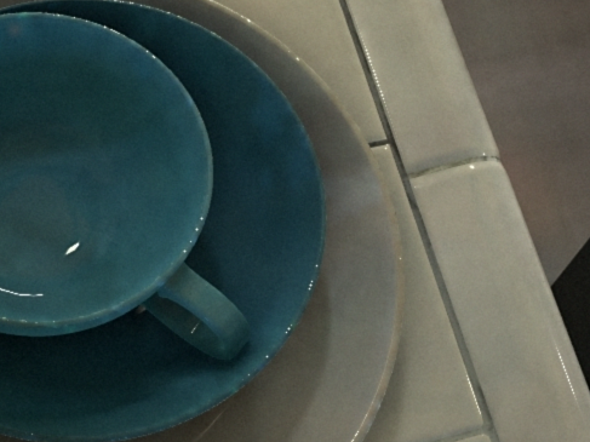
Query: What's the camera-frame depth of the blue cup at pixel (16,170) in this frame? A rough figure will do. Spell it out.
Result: forty-four centimetres
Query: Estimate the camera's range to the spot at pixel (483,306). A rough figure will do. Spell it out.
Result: forty-six centimetres
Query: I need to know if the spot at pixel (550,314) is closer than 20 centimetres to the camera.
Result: no
